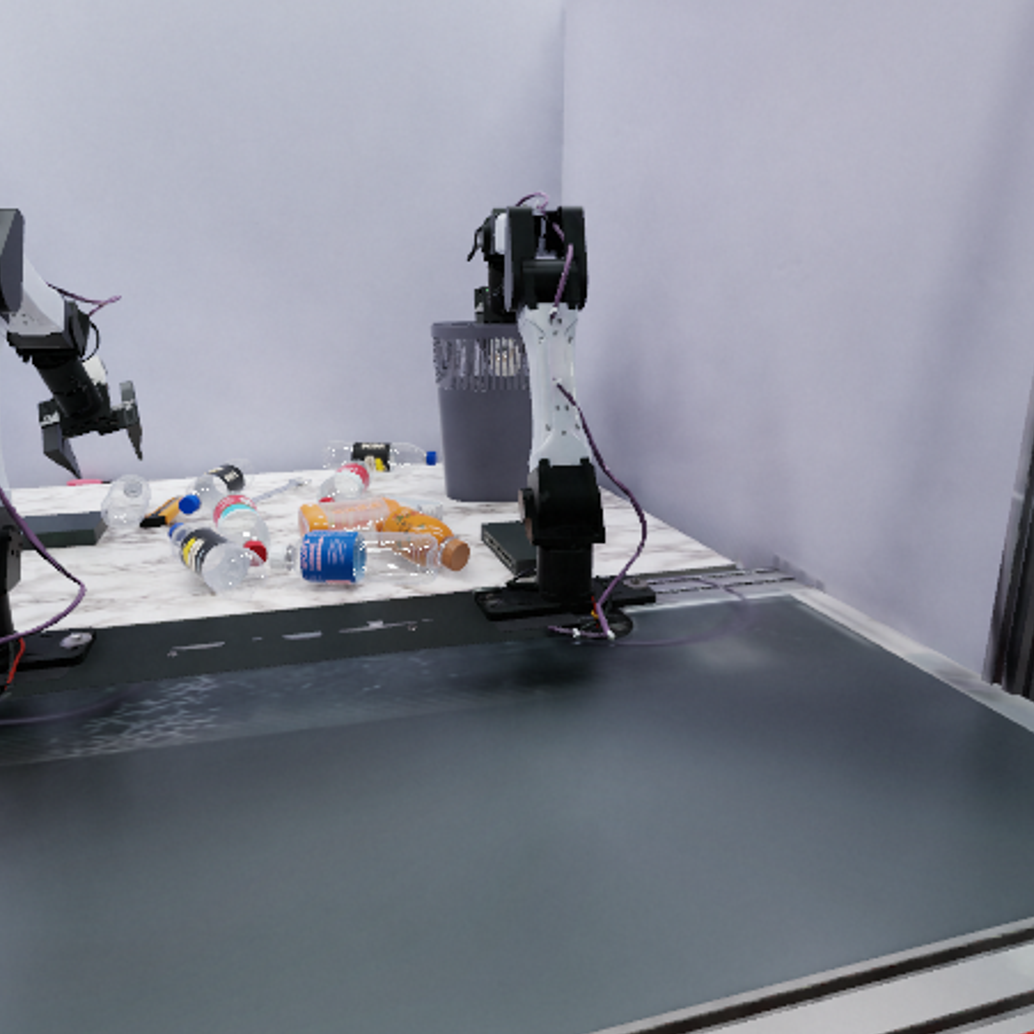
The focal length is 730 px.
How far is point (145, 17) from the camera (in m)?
1.32
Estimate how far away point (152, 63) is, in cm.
133.4
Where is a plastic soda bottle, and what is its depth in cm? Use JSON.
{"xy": [209, 562], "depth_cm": 85.3}
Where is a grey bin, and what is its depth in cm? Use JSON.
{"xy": [494, 468], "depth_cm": 123.8}
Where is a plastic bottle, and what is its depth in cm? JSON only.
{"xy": [329, 558], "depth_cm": 87.3}
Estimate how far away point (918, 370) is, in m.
0.72
